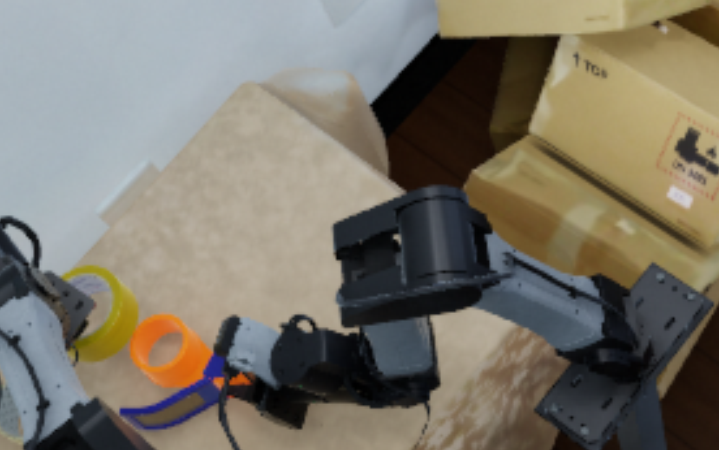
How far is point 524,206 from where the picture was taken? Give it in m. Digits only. 1.61
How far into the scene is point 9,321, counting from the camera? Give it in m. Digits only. 1.14
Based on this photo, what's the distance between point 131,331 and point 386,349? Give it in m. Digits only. 0.39
